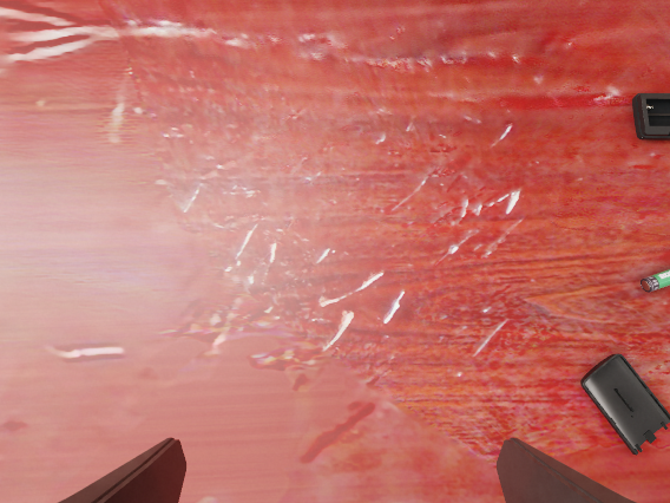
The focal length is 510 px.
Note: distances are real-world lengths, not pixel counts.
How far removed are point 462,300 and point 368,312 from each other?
0.07 metres

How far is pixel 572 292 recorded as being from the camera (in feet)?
1.19

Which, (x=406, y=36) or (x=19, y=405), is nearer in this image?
(x=19, y=405)

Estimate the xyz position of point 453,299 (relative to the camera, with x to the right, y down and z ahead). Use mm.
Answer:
(83, 33, 360)

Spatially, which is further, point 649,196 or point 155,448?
point 649,196

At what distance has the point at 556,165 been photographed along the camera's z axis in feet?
1.25

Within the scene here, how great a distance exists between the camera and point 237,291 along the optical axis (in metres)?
0.36

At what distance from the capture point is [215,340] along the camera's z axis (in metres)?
0.35

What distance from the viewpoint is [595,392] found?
1.139ft

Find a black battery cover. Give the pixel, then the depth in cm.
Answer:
[625,400], 34.6 cm

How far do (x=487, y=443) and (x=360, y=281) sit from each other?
0.448ft

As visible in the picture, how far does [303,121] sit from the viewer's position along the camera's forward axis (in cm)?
38.2

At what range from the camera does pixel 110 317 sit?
35.1cm

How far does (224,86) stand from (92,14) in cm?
12.1

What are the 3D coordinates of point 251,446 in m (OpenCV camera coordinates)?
(-0.055, 0.128, 0.337)

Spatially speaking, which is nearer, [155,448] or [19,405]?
[155,448]

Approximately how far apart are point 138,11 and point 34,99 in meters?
0.10

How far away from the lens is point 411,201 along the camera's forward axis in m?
0.37
